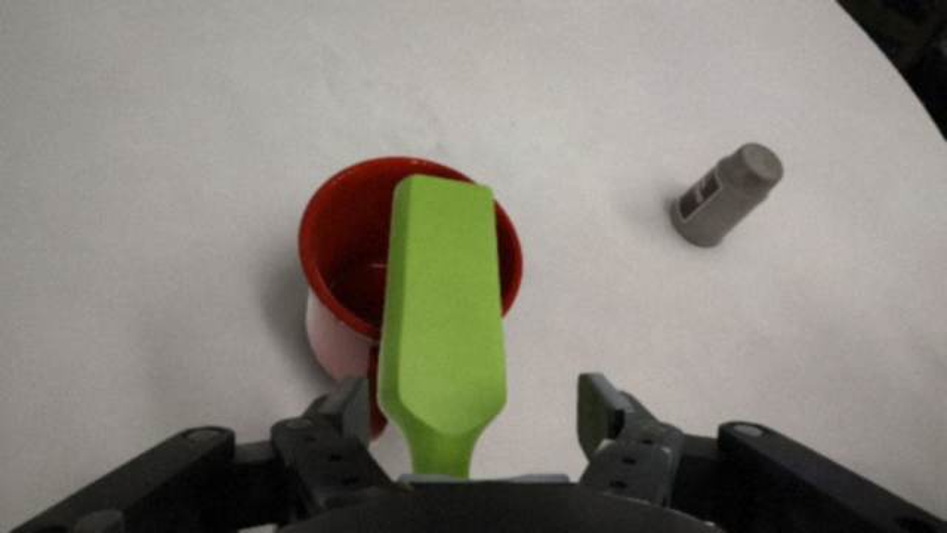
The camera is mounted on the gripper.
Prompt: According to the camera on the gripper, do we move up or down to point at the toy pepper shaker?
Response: up

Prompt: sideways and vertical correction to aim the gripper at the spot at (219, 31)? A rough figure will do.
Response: left 0.17 metres, up 0.17 metres

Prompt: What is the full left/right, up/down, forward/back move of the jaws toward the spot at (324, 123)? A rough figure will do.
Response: left 0.09 metres, up 0.11 metres, forward 0.19 metres

